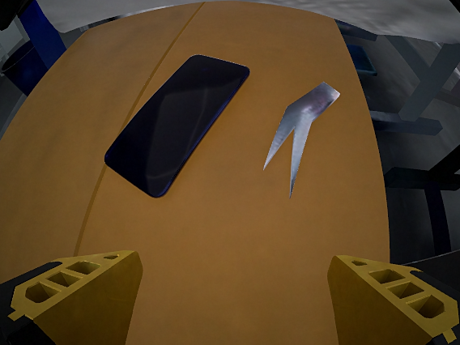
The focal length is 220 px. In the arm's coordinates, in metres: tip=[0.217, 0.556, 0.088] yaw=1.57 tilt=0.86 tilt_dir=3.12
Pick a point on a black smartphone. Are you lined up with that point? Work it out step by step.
Black smartphone: at (191, 87)
Spot straight below the gripper: (234, 272)
Gap right in the picture ≈ -0.047 m
Gap up in the picture ≈ 0.171 m
Picture right, in the arm's axes = (cos(yaw), sin(yaw)) = (cos(1.57), sin(1.57)) = (0.001, 1.000)
Picture up, in the arm's axes = (-sin(yaw), cos(yaw)) = (-1.000, 0.001)
Move = gap right * picture right + gap up * picture up = -0.047 * (0.001, 1.000) + 0.171 * (-1.000, 0.001) = (-0.171, -0.047) m
Goal = tip + move = (0.217, 0.556) + (-0.171, -0.047) = (0.046, 0.509) m
Length of the move = sqrt((-0.171)^2 + (-0.047)^2) = 0.177 m
Lined up (within 0.02 m)? 0.177 >= 0.02, so no
